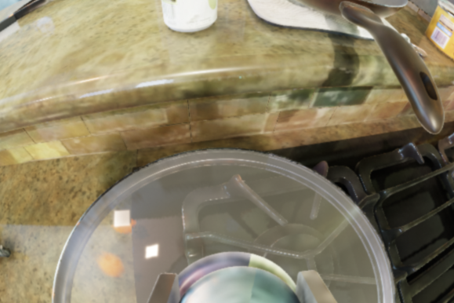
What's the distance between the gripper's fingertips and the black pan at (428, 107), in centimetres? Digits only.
12.6
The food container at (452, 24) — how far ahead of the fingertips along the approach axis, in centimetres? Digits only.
13.8
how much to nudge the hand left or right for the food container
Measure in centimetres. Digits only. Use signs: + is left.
-32.7
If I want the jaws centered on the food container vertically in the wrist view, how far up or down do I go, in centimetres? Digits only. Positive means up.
+21.3
